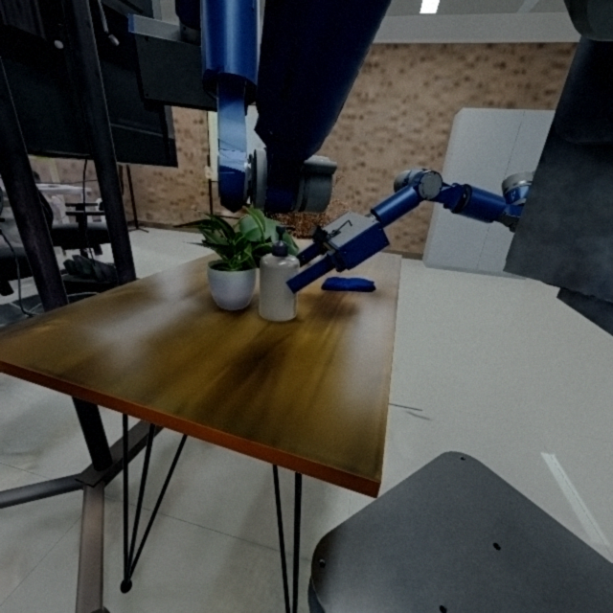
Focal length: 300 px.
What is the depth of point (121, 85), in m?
0.903
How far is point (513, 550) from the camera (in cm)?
58.8
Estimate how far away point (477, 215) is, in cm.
61.9
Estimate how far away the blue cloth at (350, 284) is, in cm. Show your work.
Actual size ≈ 13.1 cm
Edges: (322, 283), (375, 285)
Size in the image = √((375 − 322)² + (285 − 283)²) = 53 px
Depth = focal length × actual size ÷ size in the image = 300 × 13.1 ÷ 53 = 74.2 cm
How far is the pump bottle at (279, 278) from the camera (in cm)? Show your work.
Actual size ≈ 17.4 cm
Edges: (279, 225), (279, 320)
Size in the image = 320 − 225 = 95 px
Depth = focal length × actual size ÷ size in the image = 300 × 17.4 ÷ 95 = 54.9 cm
